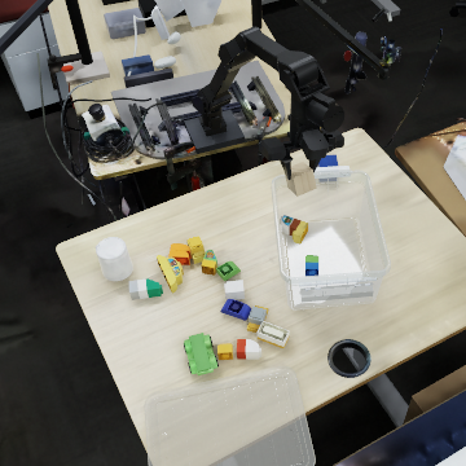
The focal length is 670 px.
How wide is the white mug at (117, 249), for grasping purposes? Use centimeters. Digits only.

7

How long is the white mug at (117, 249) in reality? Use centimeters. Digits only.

11

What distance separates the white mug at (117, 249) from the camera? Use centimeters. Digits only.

154

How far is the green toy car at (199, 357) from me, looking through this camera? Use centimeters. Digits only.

143

